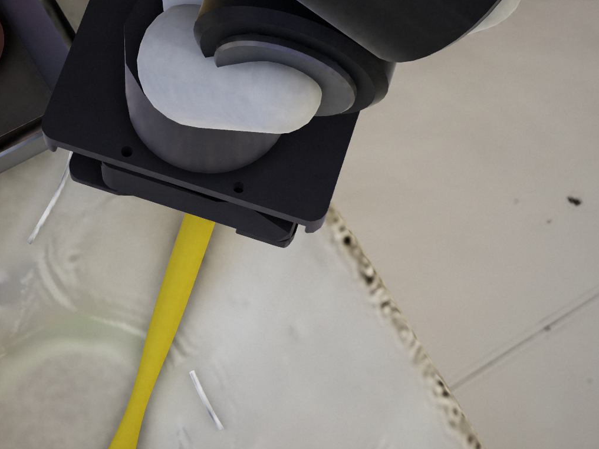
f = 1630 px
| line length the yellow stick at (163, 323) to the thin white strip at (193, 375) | 0.9 inches. |
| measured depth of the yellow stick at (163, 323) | 25.5 inches. |
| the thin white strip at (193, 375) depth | 25.5 inches. |
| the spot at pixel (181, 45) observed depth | 19.0 inches. |
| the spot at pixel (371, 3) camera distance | 15.6 inches. |
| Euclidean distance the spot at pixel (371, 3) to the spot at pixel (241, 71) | 2.7 inches. |
